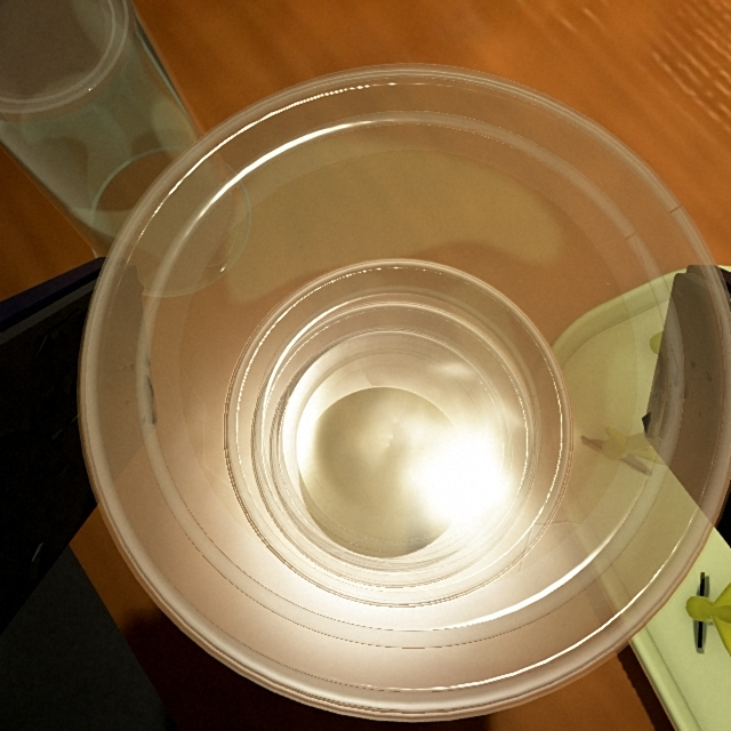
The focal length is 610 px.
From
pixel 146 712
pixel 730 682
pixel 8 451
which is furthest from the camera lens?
pixel 146 712

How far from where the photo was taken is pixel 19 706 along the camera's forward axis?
1.754 ft

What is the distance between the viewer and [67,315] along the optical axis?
0.224 feet

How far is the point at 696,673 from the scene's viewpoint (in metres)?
0.283

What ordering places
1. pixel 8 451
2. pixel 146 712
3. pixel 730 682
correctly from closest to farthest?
pixel 8 451
pixel 730 682
pixel 146 712

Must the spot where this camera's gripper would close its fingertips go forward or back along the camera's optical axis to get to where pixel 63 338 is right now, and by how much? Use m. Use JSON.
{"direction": "back", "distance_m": 0.024}

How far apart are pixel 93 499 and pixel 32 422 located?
17 mm

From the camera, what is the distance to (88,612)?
1.807ft

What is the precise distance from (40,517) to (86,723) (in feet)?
1.938

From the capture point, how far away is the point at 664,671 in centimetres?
28.0

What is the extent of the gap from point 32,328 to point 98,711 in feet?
1.952

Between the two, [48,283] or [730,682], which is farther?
[730,682]

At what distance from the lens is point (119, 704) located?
1.752 feet

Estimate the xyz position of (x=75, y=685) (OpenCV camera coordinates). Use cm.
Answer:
(-25.3, 28.0, 53.8)

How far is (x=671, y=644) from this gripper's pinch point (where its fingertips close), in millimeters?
274

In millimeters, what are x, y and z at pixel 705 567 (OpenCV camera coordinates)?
(161, 95, 291)

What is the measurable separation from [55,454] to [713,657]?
31.7 centimetres

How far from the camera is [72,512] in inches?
2.72

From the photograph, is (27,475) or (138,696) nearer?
(27,475)

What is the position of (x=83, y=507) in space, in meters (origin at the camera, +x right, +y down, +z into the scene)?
(-0.033, 0.017, 0.072)

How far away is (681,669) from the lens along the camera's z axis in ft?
0.932

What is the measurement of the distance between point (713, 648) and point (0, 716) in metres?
0.566

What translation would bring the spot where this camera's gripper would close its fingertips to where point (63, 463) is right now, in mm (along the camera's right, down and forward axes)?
(-38, 13, -22)

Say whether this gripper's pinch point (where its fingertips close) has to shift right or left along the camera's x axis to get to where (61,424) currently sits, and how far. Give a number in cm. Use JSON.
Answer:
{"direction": "left", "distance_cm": 3.8}

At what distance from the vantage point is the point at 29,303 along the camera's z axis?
6.6cm

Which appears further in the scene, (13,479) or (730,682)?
(730,682)

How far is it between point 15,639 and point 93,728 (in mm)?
105
